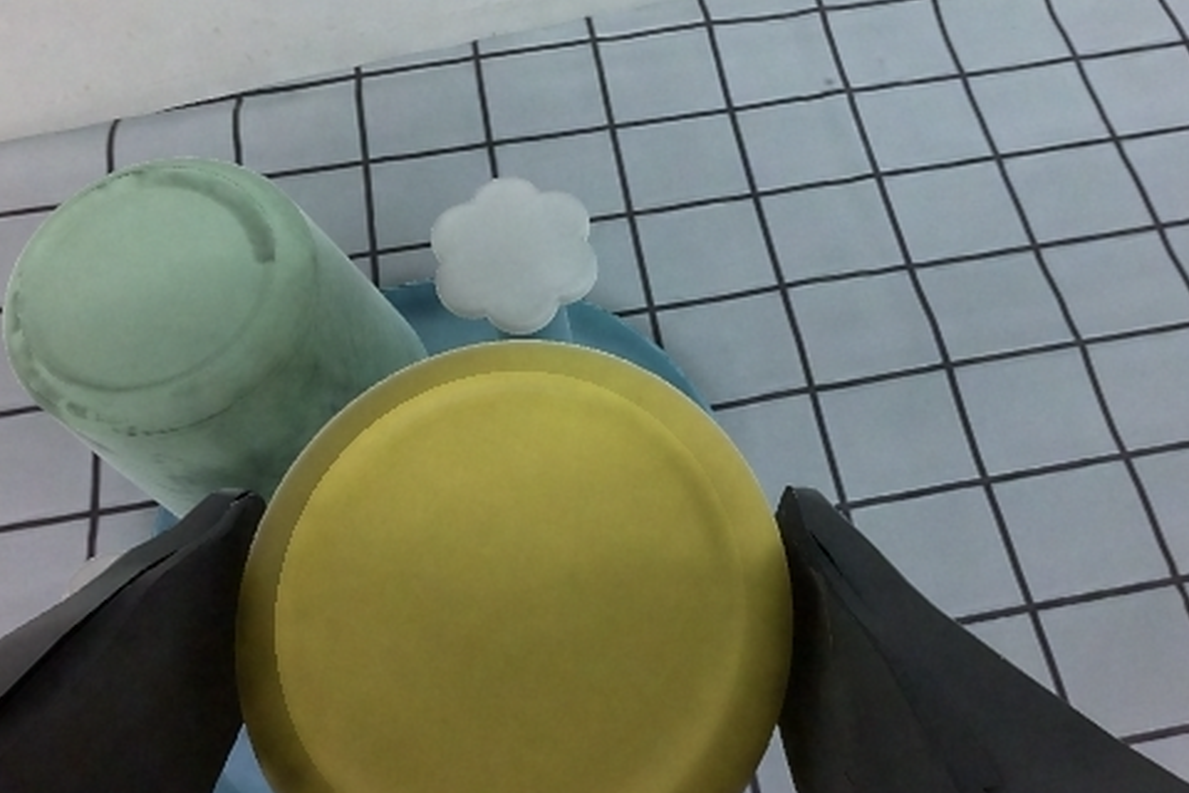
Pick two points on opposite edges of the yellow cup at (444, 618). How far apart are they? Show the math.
Real span ~ 5.5 cm
Edges: (235, 618), (792, 618)
Span in the image = 792 - 235 = 557 px
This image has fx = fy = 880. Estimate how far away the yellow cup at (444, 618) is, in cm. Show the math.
Depth = focal length * real span / span in the image = 880 * 5.5 / 557 = 8.7 cm
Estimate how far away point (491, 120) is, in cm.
33.9
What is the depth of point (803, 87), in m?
0.346
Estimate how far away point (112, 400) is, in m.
0.151
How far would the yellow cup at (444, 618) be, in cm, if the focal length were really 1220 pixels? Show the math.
Depth = focal length * real span / span in the image = 1220 * 5.5 / 557 = 12.0 cm
